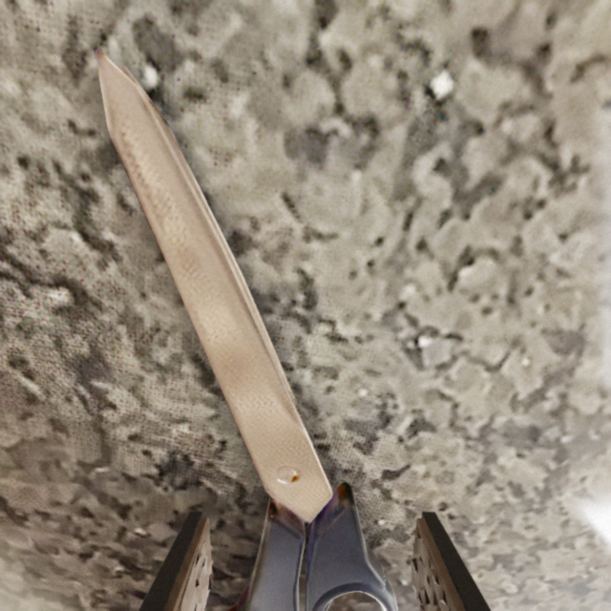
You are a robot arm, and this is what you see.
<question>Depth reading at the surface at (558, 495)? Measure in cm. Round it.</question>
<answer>The camera is 10 cm from the surface at (558, 495).</answer>
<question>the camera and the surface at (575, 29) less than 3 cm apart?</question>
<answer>No</answer>
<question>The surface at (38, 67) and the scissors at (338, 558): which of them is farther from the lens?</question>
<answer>The scissors at (338, 558) is more distant.</answer>
